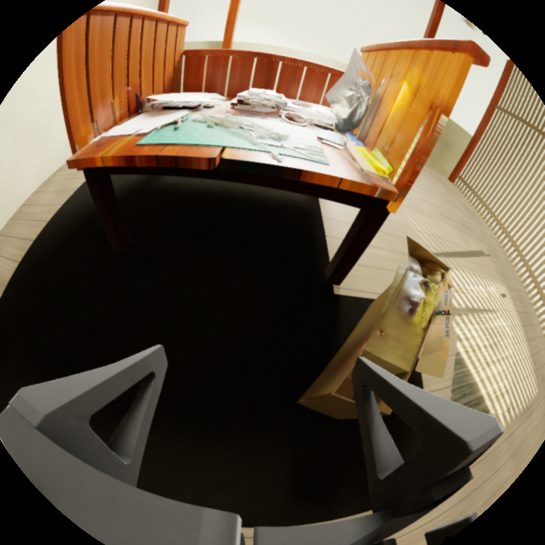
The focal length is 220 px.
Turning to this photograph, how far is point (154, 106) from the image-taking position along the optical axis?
1.765 ft

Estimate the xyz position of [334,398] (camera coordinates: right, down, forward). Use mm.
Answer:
(120, 243, 366)

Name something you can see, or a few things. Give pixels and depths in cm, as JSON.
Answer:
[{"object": "silvery-grey bag", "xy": [346, 90], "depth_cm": 60.7}, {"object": "brown cardboard box", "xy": [443, 328], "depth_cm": 43.6}, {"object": "green cutting mat", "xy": [187, 128], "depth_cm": 46.6}, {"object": "white card sheet", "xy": [146, 120], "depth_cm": 49.6}]

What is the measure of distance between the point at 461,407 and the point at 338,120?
919 millimetres

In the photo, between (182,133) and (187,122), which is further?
(187,122)

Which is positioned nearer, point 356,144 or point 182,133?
point 182,133

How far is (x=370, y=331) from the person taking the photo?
1.558 feet

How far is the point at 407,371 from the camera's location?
394mm

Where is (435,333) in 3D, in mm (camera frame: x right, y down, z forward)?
(408, 154, 432)

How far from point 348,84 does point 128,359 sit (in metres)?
0.96

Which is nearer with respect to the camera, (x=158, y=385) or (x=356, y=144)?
(x=158, y=385)

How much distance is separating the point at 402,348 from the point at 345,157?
1.635 feet

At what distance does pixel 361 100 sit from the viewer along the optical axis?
58.7 cm

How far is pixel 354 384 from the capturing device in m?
0.10

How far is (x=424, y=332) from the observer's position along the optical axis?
459 millimetres

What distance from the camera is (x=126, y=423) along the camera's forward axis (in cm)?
6.8

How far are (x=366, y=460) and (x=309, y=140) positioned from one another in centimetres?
65.4

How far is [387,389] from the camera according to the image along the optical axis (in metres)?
0.07
